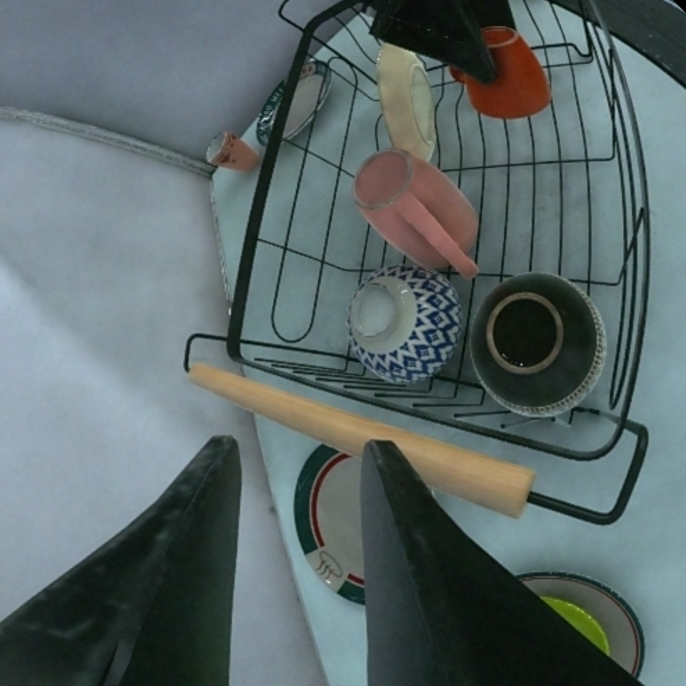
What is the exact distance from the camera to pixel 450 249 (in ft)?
0.850

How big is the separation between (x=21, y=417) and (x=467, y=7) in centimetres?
54.6

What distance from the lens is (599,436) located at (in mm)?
236

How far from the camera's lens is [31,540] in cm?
23.6

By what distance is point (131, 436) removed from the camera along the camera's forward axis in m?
0.397

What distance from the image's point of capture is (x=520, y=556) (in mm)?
256

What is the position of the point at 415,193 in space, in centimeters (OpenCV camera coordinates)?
(5.4, -10.9, 24.6)

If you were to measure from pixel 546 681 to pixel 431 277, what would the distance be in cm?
30.9

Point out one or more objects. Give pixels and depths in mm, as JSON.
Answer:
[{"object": "black dish rack", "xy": [502, 488], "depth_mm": 107}, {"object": "orange mug", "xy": [510, 54], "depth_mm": 166}, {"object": "pink mug", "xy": [408, 190], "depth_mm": 243}, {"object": "bowl", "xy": [535, 358], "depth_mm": 212}]

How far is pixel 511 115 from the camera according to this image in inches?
8.00

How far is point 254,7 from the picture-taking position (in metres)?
0.493

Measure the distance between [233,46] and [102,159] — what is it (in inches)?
14.56

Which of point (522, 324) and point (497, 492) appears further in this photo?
point (522, 324)

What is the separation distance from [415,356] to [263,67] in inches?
29.28

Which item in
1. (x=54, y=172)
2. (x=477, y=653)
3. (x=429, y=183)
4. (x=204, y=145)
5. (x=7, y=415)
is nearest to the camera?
(x=477, y=653)

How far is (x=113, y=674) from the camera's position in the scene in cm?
1.7

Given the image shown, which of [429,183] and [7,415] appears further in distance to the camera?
[7,415]

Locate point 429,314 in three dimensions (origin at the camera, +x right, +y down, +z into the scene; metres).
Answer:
(0.071, -0.024, 0.291)
